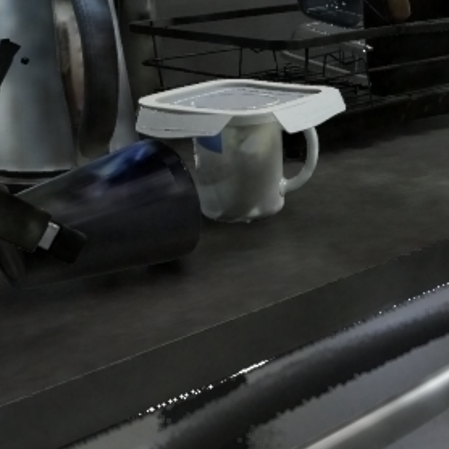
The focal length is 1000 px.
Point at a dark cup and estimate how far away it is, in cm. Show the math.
Pixel: (159, 202)
Endpoints: (76, 168), (111, 272)
Span in the image = √((111 − 76)² + (272 − 168)²) = 110 px
Real span ≈ 7.6 cm
Distance from the camera = focal length × real span ÷ span in the image = 1000 × 7.6 ÷ 110 = 69.1 cm
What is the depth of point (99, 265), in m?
0.682
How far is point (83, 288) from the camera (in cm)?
70.1
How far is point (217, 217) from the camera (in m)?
0.835
